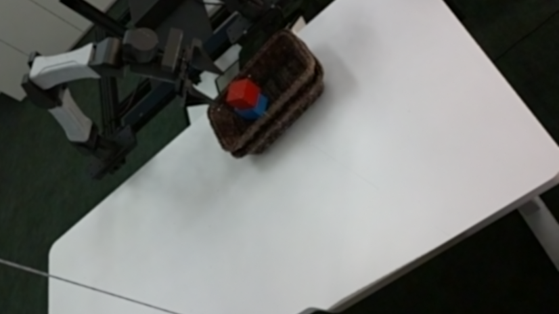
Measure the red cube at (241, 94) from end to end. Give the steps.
Real size ≈ 7.0 cm
Endpoints: (228, 92), (258, 98)
Size in pixels = sqrt((258 - 228)^2 + (98 - 92)^2) = 31 px
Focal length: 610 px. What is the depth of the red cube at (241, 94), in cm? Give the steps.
Depth = focal length * real size / size in pixels = 610 * 7.0 / 31 = 137.7 cm
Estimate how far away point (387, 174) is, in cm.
119.5
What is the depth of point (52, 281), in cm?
191.6
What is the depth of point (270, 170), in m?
1.430
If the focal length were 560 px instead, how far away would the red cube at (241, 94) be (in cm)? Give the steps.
Depth = focal length * real size / size in pixels = 560 * 7.0 / 31 = 126.5 cm
